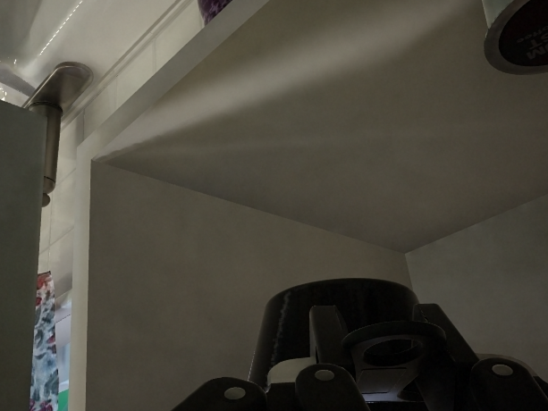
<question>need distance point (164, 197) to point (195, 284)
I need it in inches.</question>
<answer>2.0 inches</answer>
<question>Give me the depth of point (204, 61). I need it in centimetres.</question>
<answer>25.0 centimetres</answer>
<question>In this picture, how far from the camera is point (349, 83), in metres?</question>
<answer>0.276 metres</answer>
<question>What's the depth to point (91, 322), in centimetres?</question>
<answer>27.2 centimetres</answer>
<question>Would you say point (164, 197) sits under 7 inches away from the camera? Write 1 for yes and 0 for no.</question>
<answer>0</answer>
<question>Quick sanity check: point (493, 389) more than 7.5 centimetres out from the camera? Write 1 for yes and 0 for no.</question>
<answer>1</answer>
